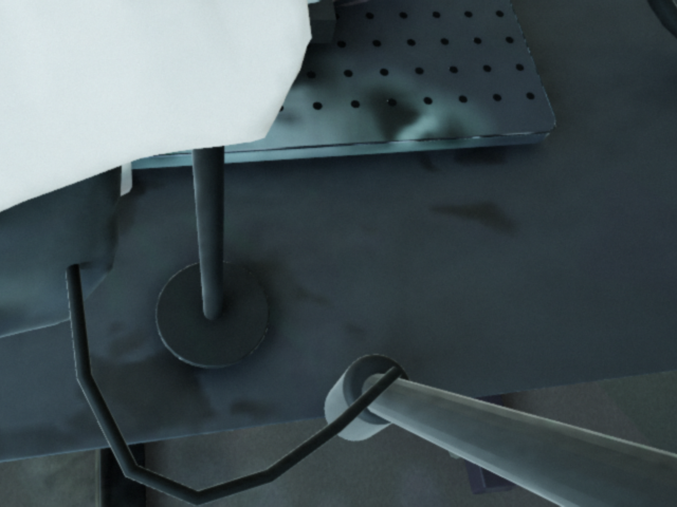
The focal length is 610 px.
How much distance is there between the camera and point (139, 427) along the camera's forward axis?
0.31 metres

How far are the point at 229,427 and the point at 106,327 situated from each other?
86mm

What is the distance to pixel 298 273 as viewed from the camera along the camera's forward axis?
358 mm

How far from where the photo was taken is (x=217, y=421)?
315mm

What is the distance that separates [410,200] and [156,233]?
0.525ft

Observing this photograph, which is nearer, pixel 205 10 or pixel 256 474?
pixel 205 10

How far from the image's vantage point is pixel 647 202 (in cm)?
42.2

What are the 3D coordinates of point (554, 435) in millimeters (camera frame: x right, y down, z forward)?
(49, 41, 138)

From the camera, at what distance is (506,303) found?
372mm

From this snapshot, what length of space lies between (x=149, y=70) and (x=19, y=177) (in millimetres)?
39

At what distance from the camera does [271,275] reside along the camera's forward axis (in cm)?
35.5

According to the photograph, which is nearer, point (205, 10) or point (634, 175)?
point (205, 10)

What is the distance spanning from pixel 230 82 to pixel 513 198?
295 millimetres

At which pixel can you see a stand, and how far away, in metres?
(206, 330), 0.316 metres

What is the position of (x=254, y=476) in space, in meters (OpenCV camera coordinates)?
(-0.028, 0.075, 0.203)

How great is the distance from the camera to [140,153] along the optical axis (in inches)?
5.85

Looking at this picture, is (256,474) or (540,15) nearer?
(256,474)

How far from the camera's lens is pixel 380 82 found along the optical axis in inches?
15.84
